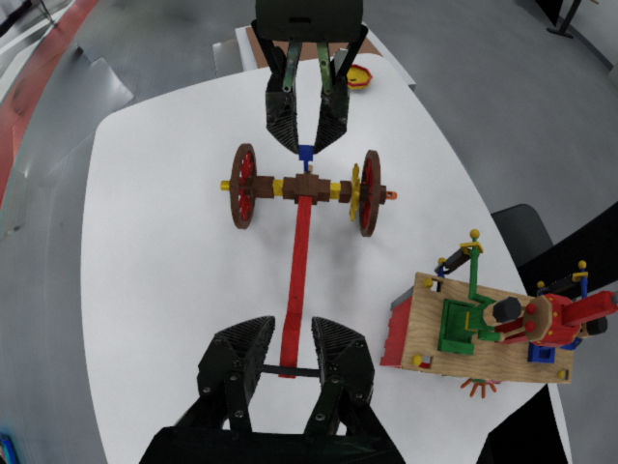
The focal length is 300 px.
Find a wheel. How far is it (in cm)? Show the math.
Position in the image: (368, 206)
Edges: (364, 236), (371, 150)
Size in the image = √((371 − 364)² + (236 − 150)²) = 86 px
Actual size ≈ 9.6 cm
Distance = focal length × actual size / size in the image = 300 × 9.6 / 86 = 33.5 cm
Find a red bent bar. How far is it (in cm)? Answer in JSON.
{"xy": [297, 271], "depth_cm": 29.4}
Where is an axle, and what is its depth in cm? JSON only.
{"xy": [300, 188], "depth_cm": 33.1}
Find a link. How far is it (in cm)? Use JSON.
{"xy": [553, 286], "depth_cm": 22.3}
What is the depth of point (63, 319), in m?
1.06
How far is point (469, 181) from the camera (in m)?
0.41
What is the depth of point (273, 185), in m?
0.33
